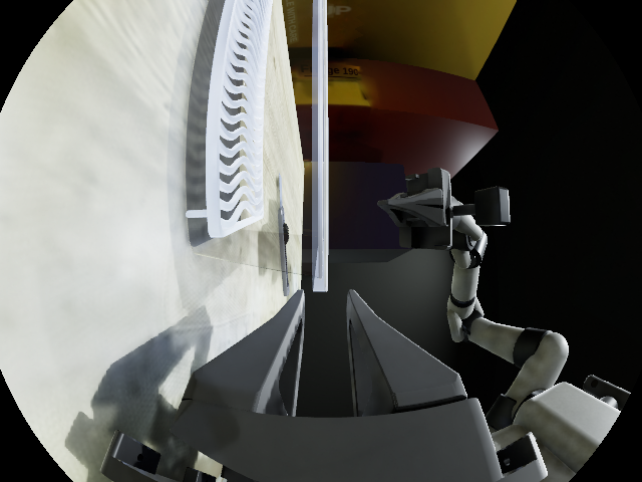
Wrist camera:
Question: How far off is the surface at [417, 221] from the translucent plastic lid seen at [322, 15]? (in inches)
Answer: I'd say 9.8 inches.

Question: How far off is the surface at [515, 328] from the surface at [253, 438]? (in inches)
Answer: I'd say 22.4 inches.

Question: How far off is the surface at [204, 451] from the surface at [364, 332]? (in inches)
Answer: I'd say 2.3 inches.

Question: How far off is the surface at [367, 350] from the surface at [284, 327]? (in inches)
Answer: I'd say 1.1 inches.

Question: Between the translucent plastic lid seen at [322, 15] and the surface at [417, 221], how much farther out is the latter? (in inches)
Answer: I'd say 8.2 inches.

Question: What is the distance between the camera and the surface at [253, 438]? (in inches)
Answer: Approximately 1.4 inches.

